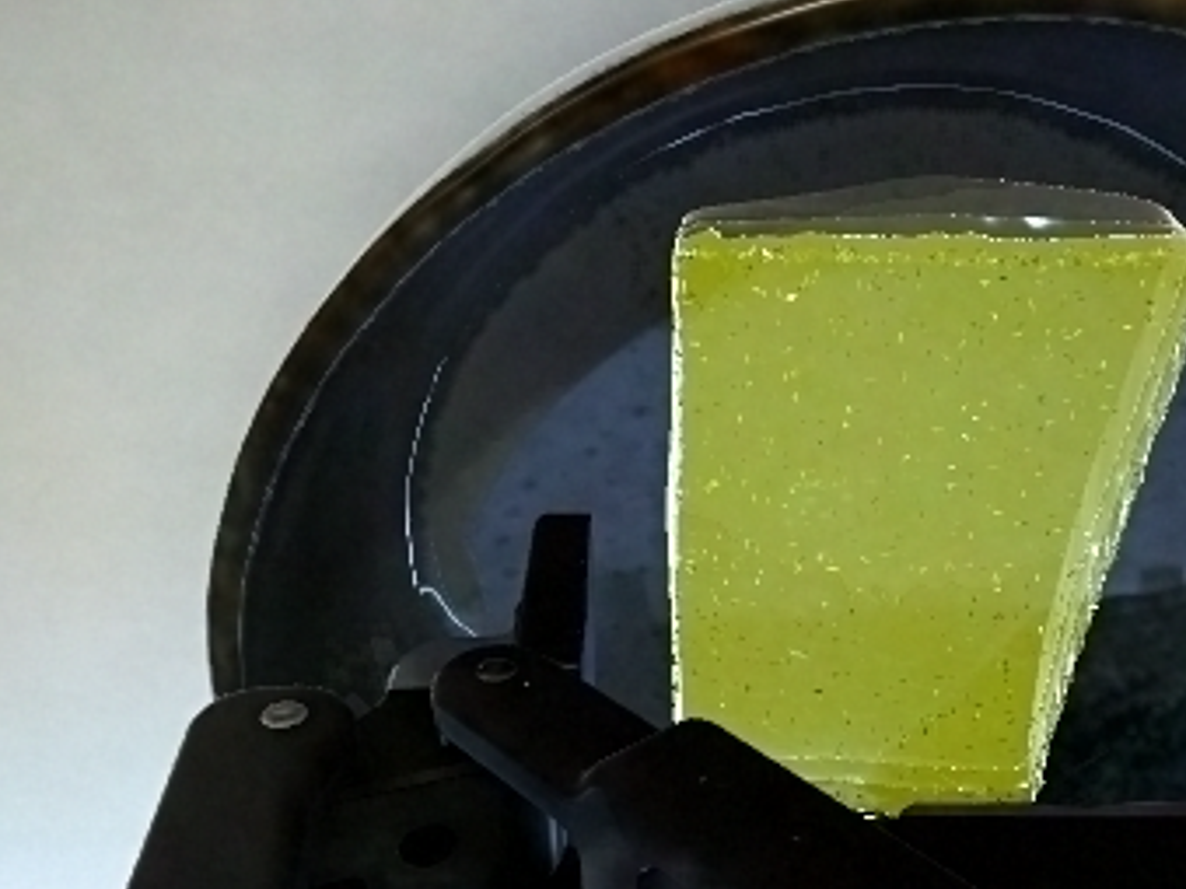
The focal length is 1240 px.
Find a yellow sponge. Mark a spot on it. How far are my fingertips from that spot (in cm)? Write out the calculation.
Where the fingertips would meet: pixel (909, 532), depth: about 17.3 cm
Yellow sponge: pixel (932, 390), depth: about 17.1 cm
Ahead = object depth - fingertip depth = 17.1 - 17.3 = -0.2 cm
Right of the fingertips: about 0.3 cm
Down from the fingertips: about -2.0 cm
Straight-line distance = sqrt(ahead^2 + right^2 + down^2) = sqrt((-0.2)^2 + 0.3^2 + (-2.0)^2) = 2.0 cm
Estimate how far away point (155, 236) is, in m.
0.191
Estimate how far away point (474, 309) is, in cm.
17.5
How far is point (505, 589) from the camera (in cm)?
21.6
